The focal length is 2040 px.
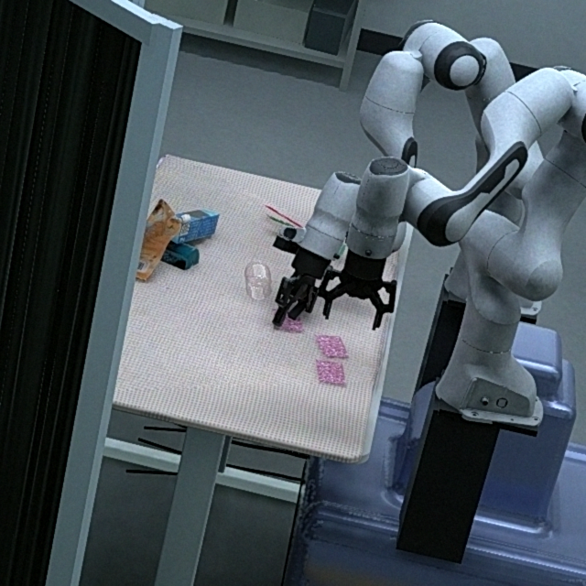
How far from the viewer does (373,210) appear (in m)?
3.735

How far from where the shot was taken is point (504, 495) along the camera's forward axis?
444.1 cm

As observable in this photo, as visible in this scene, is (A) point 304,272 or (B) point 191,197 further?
(B) point 191,197

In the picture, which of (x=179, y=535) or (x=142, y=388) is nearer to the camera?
(x=142, y=388)

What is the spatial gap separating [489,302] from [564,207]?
0.801ft

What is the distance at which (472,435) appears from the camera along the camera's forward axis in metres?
4.143

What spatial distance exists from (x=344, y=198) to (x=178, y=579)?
0.882m

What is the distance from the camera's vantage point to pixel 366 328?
14.359ft

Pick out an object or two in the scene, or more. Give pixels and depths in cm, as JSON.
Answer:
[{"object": "pink card", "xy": [339, 348], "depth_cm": 426.4}, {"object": "pink patterned rectangle", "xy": [337, 373], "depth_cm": 416.8}]

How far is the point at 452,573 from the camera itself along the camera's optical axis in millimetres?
4325

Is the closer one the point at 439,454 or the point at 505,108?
the point at 505,108

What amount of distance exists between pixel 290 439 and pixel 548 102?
80.4cm

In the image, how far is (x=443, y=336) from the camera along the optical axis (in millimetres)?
4612

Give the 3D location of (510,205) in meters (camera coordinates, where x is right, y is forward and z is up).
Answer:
(0.480, 4.503, 0.193)

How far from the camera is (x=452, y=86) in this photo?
4.218m

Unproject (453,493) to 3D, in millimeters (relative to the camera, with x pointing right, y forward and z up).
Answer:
(331, 4208, -414)

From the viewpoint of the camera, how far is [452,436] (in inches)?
163.34

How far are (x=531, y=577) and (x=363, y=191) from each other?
1.050m
